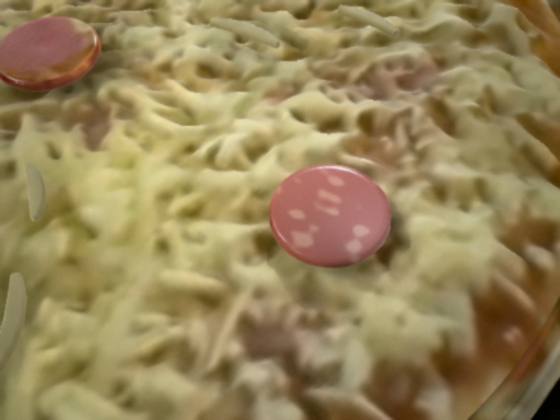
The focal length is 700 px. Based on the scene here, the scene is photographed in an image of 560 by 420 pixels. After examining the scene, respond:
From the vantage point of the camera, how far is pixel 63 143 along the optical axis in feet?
0.676

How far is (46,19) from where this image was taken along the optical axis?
23.4cm

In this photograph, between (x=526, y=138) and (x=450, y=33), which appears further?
(x=450, y=33)

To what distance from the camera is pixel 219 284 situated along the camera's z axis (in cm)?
17.4

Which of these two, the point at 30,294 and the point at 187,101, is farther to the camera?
the point at 187,101

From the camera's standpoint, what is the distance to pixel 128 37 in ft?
0.775

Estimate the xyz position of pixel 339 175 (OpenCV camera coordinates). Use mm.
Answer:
(16, -9, 184)

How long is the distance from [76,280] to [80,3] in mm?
121

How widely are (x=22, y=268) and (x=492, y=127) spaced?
0.132 metres

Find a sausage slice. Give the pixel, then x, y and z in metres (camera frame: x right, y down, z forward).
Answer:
(46,68), at (-0.073, -0.044, 0.218)

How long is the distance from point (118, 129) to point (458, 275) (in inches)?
4.22

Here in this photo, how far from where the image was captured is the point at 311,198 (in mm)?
179

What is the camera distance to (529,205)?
179 mm

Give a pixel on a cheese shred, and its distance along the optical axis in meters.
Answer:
(14, 319), 0.163 meters

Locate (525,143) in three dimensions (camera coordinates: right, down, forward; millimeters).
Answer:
(66, -18, 190)

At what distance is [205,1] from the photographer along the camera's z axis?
9.77 inches

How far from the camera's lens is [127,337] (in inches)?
6.60

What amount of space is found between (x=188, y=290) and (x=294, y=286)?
0.027 m

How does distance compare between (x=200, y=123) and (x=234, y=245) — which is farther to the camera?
(x=200, y=123)
